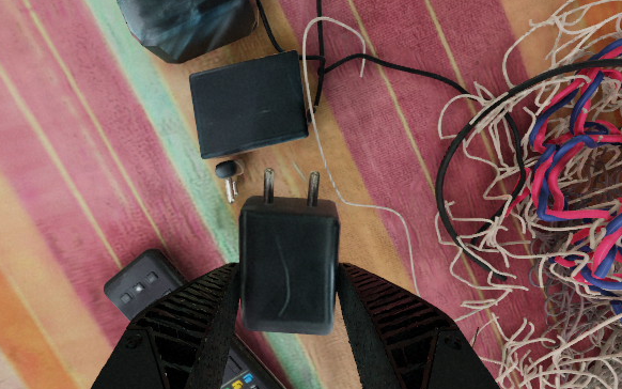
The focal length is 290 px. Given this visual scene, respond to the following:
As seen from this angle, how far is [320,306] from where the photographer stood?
12.4cm

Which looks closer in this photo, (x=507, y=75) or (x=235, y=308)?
(x=235, y=308)

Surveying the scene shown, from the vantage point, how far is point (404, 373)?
0.260ft

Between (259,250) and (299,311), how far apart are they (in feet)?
0.10

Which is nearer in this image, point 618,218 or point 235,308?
point 235,308

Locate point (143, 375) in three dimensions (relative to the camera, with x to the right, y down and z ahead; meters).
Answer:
(-0.043, 0.046, 0.071)

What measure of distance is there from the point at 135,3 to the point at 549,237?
0.29 meters

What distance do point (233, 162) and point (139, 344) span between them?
0.10 metres

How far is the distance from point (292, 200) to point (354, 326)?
0.06 metres

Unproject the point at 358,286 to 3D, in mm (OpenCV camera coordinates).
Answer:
(16, 35, 114)

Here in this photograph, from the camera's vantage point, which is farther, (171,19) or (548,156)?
(548,156)

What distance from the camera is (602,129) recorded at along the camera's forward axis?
0.20 meters

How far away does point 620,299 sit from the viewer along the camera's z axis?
0.19m

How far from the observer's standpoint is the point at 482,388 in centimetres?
7.7

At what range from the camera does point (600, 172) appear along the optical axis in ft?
0.69

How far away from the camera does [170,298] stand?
0.10m

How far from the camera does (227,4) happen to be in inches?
5.57

